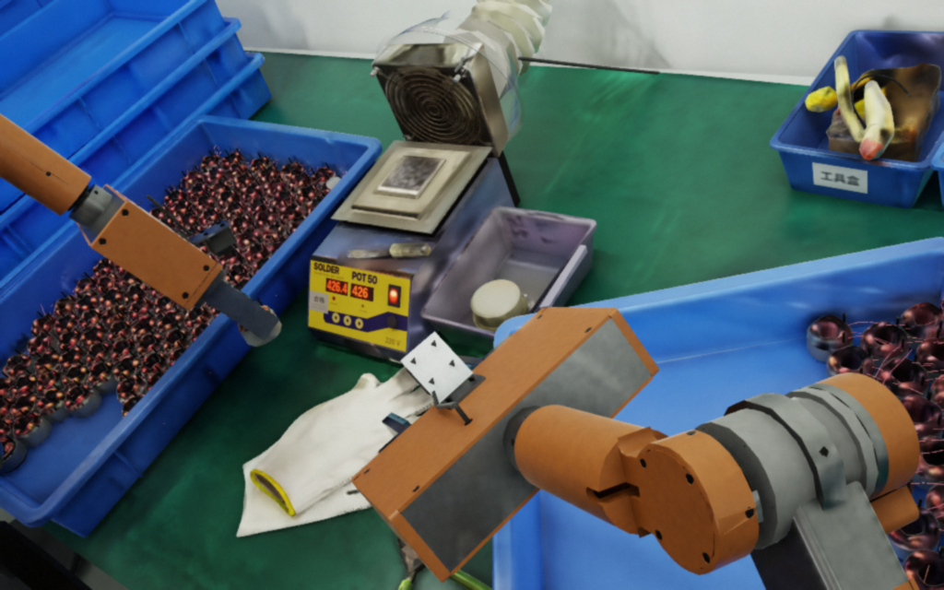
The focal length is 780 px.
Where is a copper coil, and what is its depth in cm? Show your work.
Position in the image: (835, 334)
Opposite edges: (807, 349), (848, 323)
Span in pixels = sqrt((848 - 807)^2 + (349 - 323)^2) = 49 px
Actual span: about 3.9 cm
Depth = focal length * actual span / span in pixels = 780 * 3.9 / 49 = 62.1 cm
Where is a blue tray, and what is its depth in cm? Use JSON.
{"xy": [247, 82], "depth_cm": 126.6}
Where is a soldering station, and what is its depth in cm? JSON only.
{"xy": [348, 296], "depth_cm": 81.4}
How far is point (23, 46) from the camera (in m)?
1.345
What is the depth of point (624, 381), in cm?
41.0
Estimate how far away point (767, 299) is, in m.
0.658
